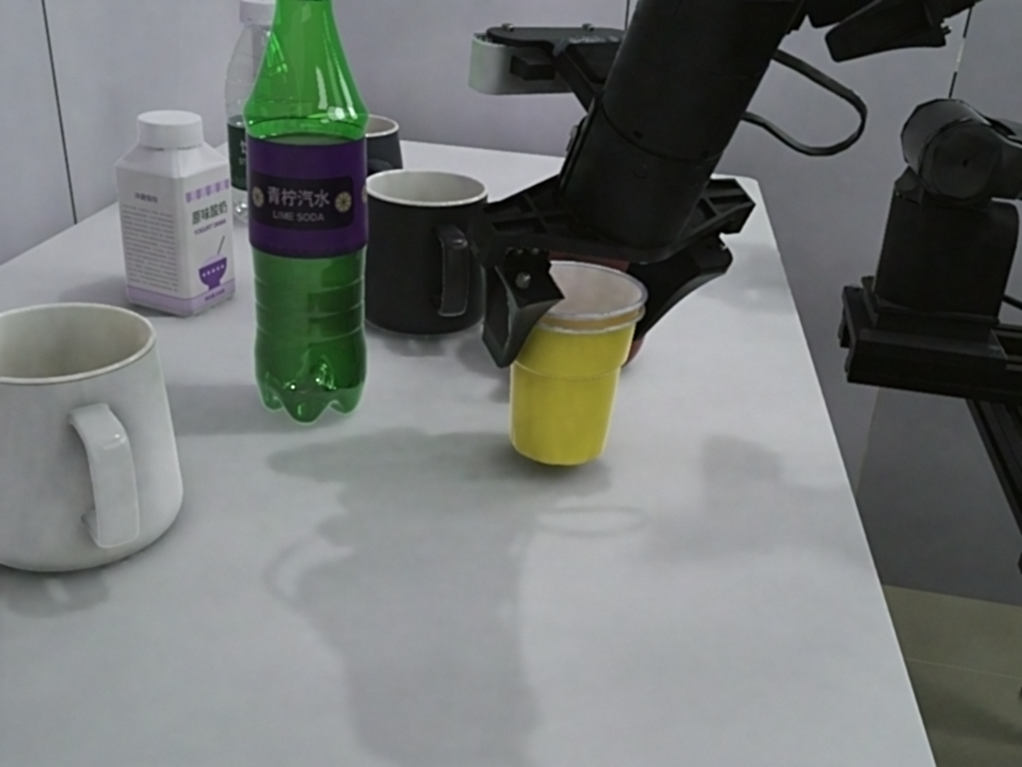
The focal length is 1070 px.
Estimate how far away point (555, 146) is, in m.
1.181
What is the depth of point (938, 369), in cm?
82.8
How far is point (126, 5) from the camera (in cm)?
90.3
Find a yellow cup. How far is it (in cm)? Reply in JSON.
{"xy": [544, 409], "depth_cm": 53.0}
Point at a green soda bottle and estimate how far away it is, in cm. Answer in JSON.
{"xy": [316, 347], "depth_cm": 56.2}
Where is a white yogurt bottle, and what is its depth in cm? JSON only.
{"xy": [193, 277], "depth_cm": 70.1}
